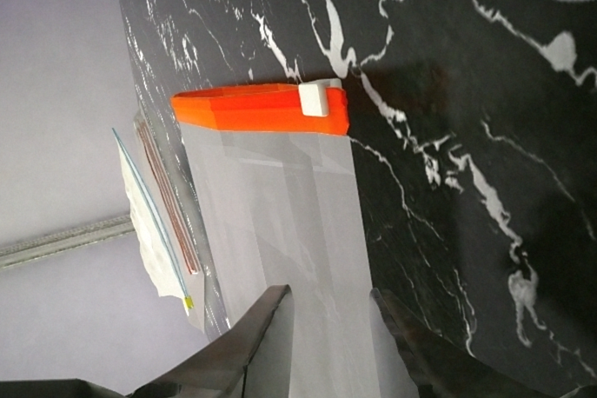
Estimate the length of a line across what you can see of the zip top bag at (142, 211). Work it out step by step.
Real span ≈ 25.4 cm
Edge pixels: (111, 127), (173, 295)
Span in the image = √((173 - 111)² + (295 - 127)²) = 179 px
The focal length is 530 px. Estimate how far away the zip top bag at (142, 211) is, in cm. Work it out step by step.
Depth = focal length × real span / span in the image = 530 × 25.4 / 179 = 75.2 cm
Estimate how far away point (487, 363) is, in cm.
15.3
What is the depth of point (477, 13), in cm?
11.8
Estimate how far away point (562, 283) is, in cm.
11.8
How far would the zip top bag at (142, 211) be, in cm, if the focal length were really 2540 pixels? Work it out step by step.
Depth = focal length × real span / span in the image = 2540 × 25.4 / 179 = 360.4 cm
